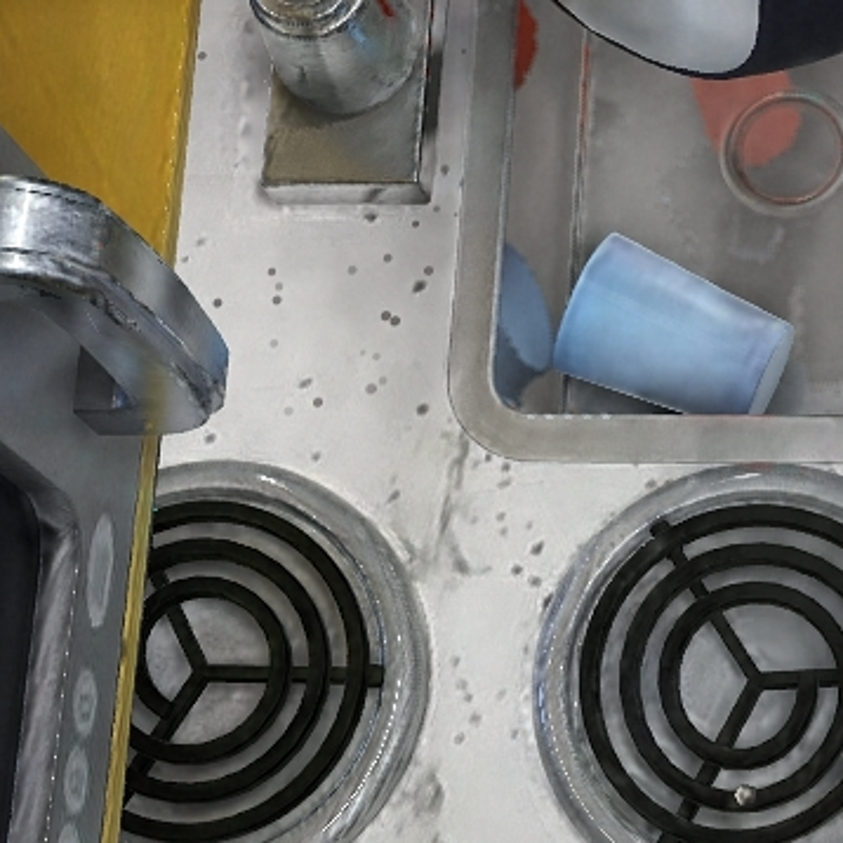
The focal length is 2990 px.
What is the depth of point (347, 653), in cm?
88.1
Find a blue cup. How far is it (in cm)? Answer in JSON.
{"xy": [740, 361], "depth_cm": 93.6}
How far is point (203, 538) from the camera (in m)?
0.897
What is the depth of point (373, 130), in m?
0.927
